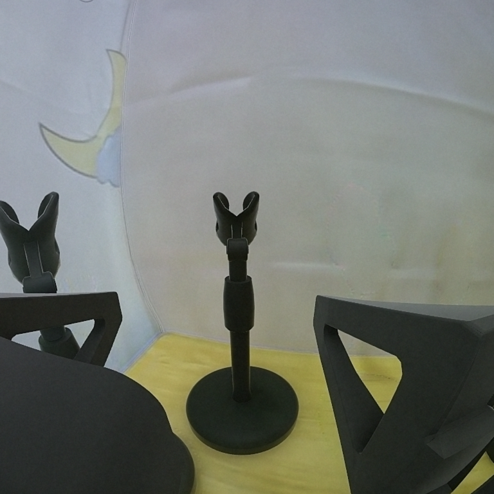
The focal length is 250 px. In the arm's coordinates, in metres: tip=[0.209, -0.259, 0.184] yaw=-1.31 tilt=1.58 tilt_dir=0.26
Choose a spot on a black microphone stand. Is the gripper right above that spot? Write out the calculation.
Black microphone stand: at (224, 411)
Spot straight below the gripper: (231, 476)
Gap right in the image ~ -0.008 m
Gap up in the image ~ 0.057 m
Image right, in the arm's axes = (cos(yaw), sin(yaw)) = (cos(-1.31), sin(-1.31)) = (0.258, -0.966)
Image up, in the arm's axes = (-sin(yaw), cos(yaw)) = (0.966, 0.258)
Move = gap right * image right + gap up * image up = -0.008 * (0.258, -0.966) + 0.057 * (0.966, 0.258) = (0.053, 0.022) m
New position = tip + move = (0.209, -0.259) + (0.053, 0.022) = (0.262, -0.237) m
Length of the move = sqrt(0.053**2 + 0.022**2) = 0.057 m
Lined up (within 0.02 m)? 0.057 >= 0.02, so no
